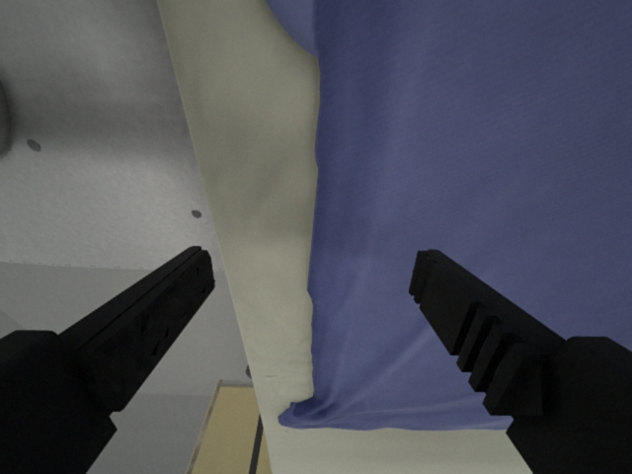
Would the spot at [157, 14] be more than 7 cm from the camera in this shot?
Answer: Yes
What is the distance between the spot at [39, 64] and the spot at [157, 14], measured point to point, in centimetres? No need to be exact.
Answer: 12 cm
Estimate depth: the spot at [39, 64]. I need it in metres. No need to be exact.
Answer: 0.18 m
